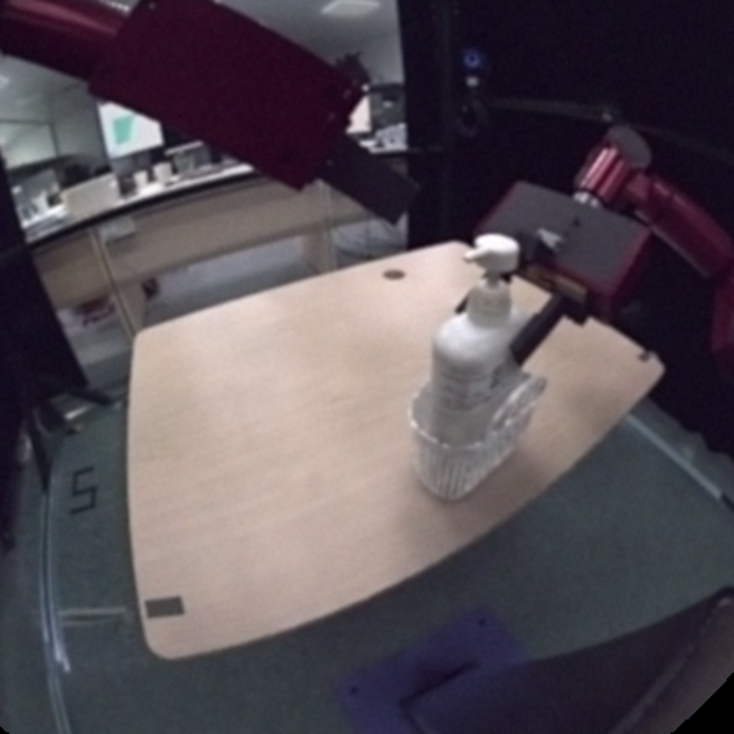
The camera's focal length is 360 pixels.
How much further away from here is point 279,400 than the white plastic slotted basket at pixel 416,411?
(A) 60 mm
(B) 119 mm
(B)
How far does point 579,447 lie from the point of view of this shot?
(A) 128 mm
(B) 384 mm
(C) 222 mm
(B)
Tell me how far into the scene point 293,297 sits, measured from the camera.
(A) 315 mm
(B) 686 mm
(B)
I need to know: is point 154,550 over 200 mm from the camera?
(A) No
(B) Yes
(B)
